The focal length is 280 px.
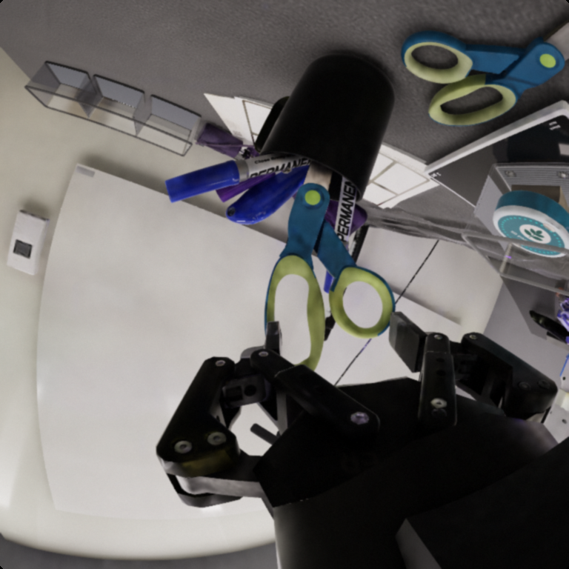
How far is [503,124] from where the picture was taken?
14.0cm

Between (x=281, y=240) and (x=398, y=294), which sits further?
(x=398, y=294)

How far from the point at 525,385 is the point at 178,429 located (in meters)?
0.119

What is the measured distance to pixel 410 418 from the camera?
0.072 m

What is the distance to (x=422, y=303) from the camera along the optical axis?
110.7 centimetres

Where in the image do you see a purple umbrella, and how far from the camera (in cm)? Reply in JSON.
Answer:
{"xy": [207, 138], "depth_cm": 40.2}

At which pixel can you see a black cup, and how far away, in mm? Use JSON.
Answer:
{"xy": [350, 114], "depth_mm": 151}

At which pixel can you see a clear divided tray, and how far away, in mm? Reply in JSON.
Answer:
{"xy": [95, 105], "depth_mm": 284}

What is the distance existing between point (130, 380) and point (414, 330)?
2.215ft

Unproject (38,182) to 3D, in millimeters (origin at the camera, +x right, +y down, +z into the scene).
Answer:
(-514, -213, 386)

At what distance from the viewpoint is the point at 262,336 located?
0.731 meters

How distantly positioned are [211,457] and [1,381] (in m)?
0.839

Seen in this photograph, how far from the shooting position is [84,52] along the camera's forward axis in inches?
8.05

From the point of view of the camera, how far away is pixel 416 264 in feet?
3.293

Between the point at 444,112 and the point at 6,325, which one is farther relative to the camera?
the point at 6,325

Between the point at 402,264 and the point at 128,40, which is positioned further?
the point at 402,264

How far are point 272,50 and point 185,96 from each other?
206 mm

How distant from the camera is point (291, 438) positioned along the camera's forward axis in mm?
70

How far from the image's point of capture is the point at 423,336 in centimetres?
12.5

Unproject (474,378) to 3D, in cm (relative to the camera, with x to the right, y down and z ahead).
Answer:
(9.8, 4.8, 11.3)
